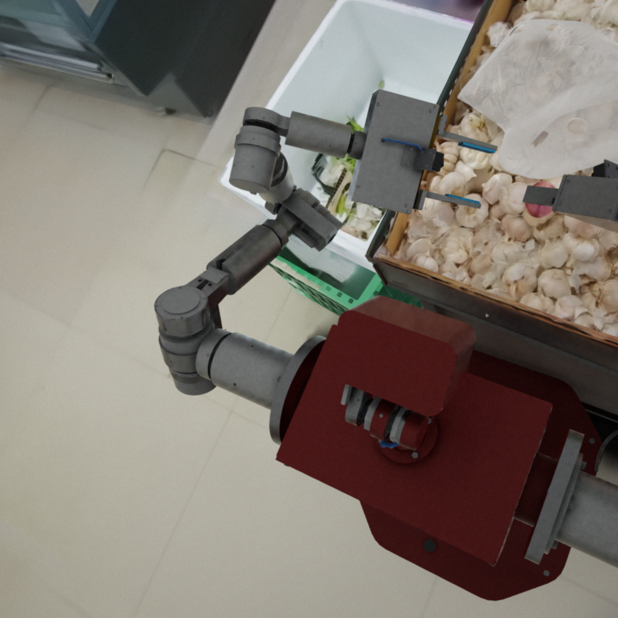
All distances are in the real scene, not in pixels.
Input: Measure how far the point at column 409, row 147 and the point at column 369, row 146 are from each other.
Output: 5.1cm.
Input: How much more distant from the viewpoint is the garlic box located at column 390, row 249 than the point at column 409, row 147?
Output: 26.6cm.
Input: closest to cam between the point at column 386, row 508 and the point at column 390, row 139?
Output: The point at column 386, row 508.
Input: The point at column 398, row 86 and the point at column 437, row 110: which is further from the camera?
Output: The point at column 398, row 86.
Input: From this vantage point, how far off is the point at column 562, row 192?
Output: 71.3cm.
